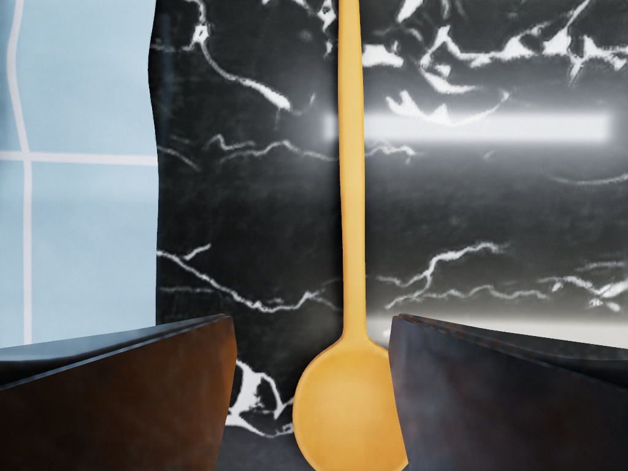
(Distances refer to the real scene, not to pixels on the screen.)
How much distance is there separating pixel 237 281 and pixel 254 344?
0.076 ft

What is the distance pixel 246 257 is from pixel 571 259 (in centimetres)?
11.1

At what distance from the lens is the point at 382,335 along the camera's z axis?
173 mm

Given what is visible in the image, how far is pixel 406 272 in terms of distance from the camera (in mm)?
171

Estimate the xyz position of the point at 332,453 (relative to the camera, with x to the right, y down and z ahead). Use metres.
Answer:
(0.006, 0.072, 0.163)

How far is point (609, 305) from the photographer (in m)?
0.168

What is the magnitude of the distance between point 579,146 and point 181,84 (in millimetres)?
135

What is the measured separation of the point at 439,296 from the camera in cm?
17.1

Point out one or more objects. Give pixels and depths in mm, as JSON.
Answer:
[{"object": "orange spoon", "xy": [333, 389], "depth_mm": 171}]

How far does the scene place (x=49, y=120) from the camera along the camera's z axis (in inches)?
6.60

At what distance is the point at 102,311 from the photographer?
0.579 feet

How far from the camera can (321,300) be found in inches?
6.81

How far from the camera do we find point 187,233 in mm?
174

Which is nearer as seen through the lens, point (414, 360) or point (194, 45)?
point (414, 360)

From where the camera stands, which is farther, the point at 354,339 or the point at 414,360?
the point at 354,339

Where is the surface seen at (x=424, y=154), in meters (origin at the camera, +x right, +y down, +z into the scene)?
(0.037, -0.027, 0.167)

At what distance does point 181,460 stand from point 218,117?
12.6 centimetres
